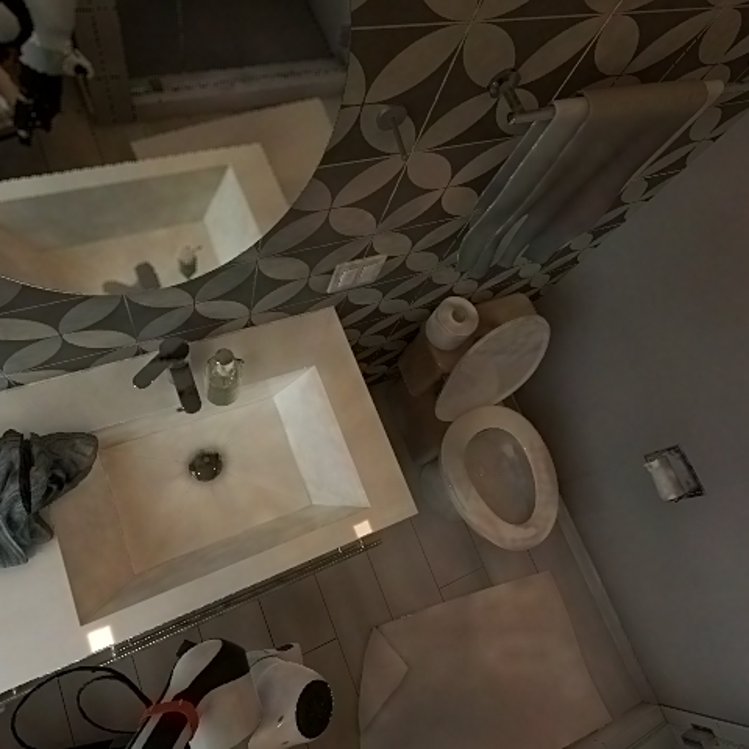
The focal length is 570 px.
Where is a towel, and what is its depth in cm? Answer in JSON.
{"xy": [599, 125], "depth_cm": 85.1}
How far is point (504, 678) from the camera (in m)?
2.01
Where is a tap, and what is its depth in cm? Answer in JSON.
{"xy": [184, 394], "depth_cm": 106.3}
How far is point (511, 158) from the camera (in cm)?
91.2
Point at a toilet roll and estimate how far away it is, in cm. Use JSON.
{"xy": [448, 333], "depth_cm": 151.1}
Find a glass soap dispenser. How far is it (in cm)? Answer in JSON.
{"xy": [222, 372], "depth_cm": 104.8}
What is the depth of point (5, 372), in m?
1.01
